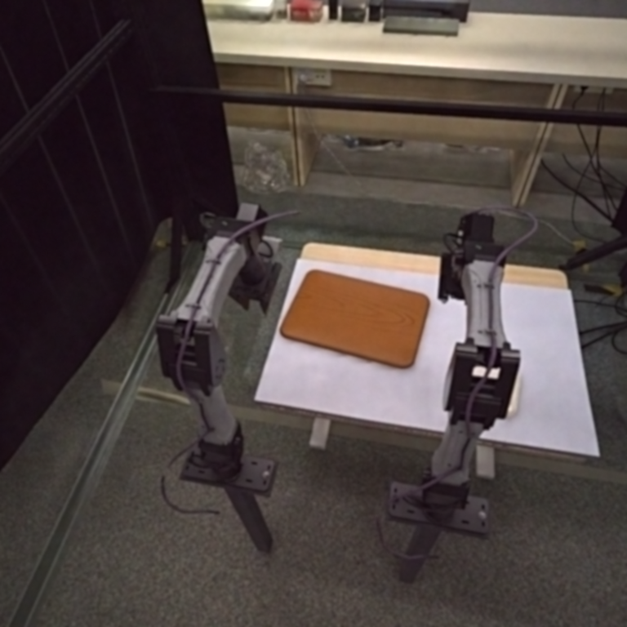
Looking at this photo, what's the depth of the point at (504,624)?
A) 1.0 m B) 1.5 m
B) 1.5 m
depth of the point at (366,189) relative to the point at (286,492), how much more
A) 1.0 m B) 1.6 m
A) 1.0 m
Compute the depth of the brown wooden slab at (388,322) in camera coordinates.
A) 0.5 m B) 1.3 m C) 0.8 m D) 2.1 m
B) 1.3 m
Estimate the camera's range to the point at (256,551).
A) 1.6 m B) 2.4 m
A) 1.6 m
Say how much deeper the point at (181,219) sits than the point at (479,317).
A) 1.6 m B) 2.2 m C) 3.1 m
A) 1.6 m
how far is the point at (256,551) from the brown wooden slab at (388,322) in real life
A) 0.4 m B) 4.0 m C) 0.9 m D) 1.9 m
C) 0.9 m
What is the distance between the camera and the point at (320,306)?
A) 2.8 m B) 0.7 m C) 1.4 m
C) 1.4 m
